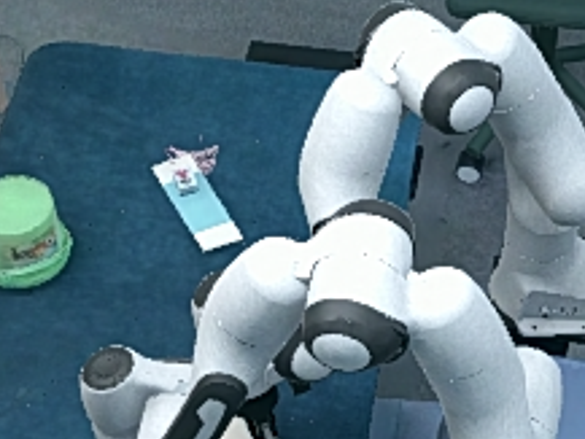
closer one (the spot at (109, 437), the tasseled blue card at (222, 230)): spot at (109, 437)
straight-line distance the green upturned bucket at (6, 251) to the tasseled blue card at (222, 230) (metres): 0.3
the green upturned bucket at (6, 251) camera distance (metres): 2.6
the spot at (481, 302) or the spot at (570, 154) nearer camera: spot at (481, 302)
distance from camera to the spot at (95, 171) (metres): 2.8
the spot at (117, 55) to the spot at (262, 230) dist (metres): 0.5
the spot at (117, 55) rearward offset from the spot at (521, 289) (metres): 0.5
